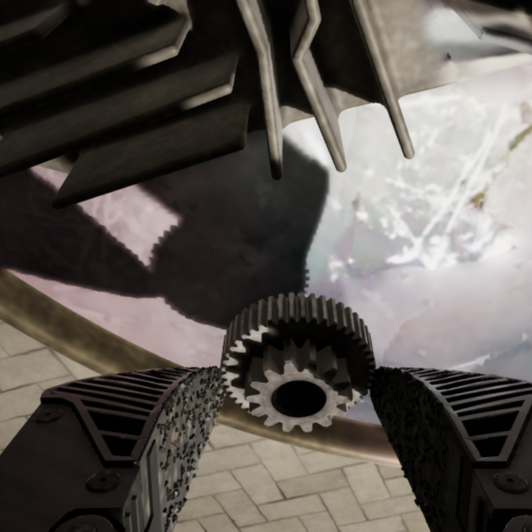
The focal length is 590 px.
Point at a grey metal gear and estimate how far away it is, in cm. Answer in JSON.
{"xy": [321, 365], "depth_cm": 14.6}
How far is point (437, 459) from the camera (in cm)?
11.2
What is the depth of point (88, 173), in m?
0.127
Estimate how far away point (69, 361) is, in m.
1.504
